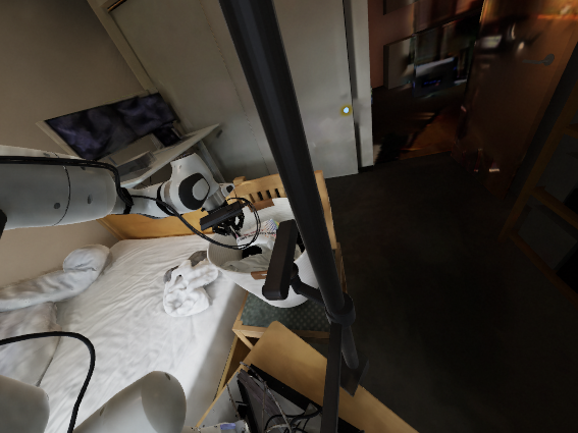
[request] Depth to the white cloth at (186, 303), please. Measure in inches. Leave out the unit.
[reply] 36.9
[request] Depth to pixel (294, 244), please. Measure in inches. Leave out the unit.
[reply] 14.7
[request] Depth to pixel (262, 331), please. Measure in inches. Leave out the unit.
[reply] 32.8
